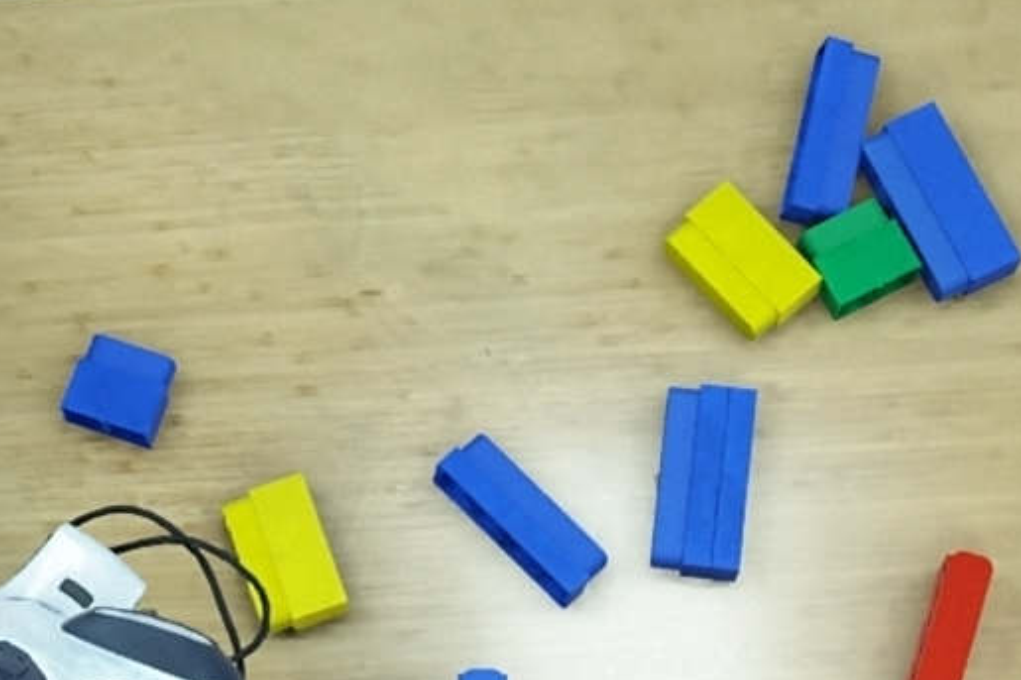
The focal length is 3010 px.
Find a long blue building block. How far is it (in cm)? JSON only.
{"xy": [922, 181], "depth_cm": 203.7}
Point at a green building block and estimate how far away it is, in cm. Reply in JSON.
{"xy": [875, 248], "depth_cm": 202.9}
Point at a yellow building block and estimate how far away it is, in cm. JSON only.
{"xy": [720, 225], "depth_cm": 203.9}
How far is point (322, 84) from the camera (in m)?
2.114
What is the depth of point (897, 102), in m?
2.085
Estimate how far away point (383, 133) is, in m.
2.103
